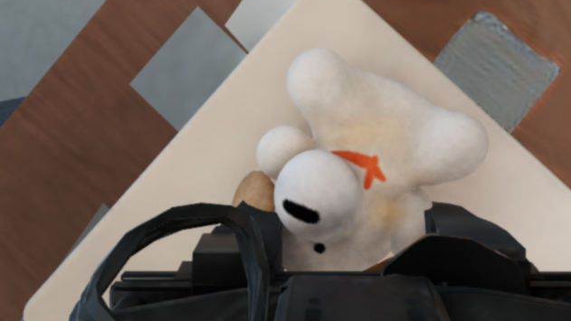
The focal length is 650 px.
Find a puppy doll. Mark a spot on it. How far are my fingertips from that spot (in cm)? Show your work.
Where the fingertips would meet: at (350, 237), depth: about 18.1 cm
Puppy doll: at (364, 140), depth: about 16.1 cm
Ahead = object depth - fingertip depth = 16.1 - 18.1 = -2.0 cm
Right of the fingertips: about 0.3 cm
Down from the fingertips: about -2.9 cm
Distance = sqrt(ahead^2 + right^2 + down^2) = sqrt((-2.0)^2 + 0.3^2 + (-2.9)^2) = 3.5 cm
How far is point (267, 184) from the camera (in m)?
0.171
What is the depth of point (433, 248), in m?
0.125
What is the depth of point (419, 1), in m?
0.300
